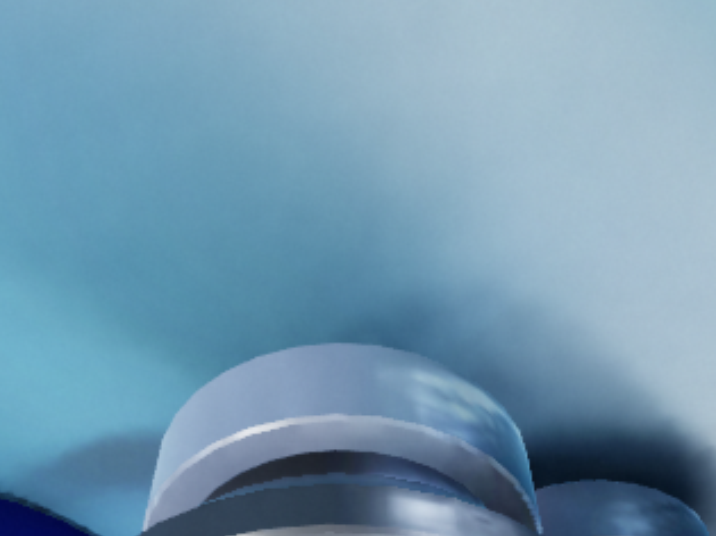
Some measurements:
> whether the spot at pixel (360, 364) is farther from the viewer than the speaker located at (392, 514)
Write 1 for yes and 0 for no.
1
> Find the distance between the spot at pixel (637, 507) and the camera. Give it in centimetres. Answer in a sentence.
The spot at pixel (637, 507) is at a depth of 15.4 centimetres.
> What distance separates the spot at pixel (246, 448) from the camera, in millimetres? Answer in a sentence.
The camera sees the spot at pixel (246, 448) at a depth of 102 millimetres.
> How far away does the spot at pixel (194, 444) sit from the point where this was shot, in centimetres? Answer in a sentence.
The distance between the lens and the spot at pixel (194, 444) is 10.5 centimetres.
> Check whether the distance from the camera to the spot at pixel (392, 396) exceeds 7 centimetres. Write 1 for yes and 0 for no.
1
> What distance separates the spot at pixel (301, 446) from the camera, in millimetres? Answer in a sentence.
The depth of the spot at pixel (301, 446) is 101 millimetres.
